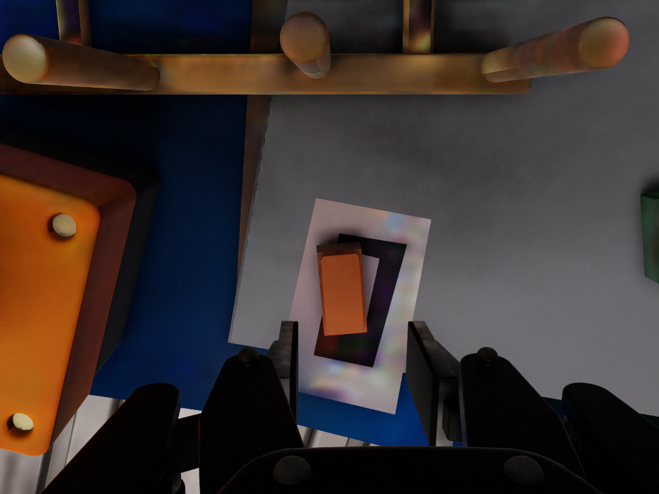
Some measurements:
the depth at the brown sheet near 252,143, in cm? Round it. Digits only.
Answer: 21
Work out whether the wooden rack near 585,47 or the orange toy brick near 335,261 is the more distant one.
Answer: orange toy brick
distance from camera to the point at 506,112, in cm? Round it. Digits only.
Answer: 20
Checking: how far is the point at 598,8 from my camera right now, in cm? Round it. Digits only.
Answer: 20
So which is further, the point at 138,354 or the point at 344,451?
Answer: point at 138,354
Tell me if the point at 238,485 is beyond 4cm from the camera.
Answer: Yes
